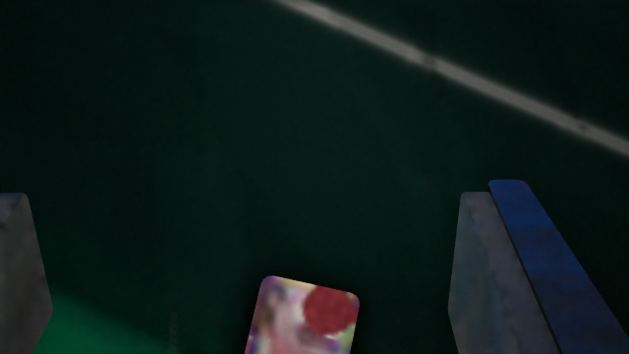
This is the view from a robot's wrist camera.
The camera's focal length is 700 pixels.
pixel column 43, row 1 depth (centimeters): 13
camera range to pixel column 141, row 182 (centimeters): 13
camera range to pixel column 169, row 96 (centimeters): 13
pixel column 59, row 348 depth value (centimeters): 12
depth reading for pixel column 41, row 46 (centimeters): 13
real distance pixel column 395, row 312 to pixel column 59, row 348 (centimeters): 6
